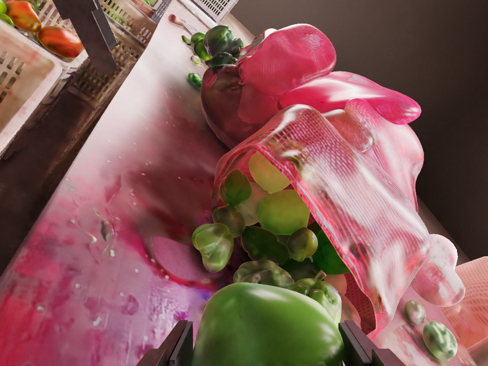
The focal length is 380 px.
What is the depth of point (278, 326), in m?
0.147
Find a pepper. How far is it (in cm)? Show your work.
Location: (220, 249)
Edge pixels: (204, 224), (225, 265)
Size in the image = sqrt((225 - 204)**2 + (265 - 224)**2) = 46 px
Physical size ~ 6.4 cm
Depth = focal length * physical size / size in the image = 380 * 6.4 / 46 = 52.9 cm
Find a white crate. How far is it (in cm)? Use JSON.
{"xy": [32, 87], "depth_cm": 74.7}
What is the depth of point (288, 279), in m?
0.499
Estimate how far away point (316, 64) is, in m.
0.754
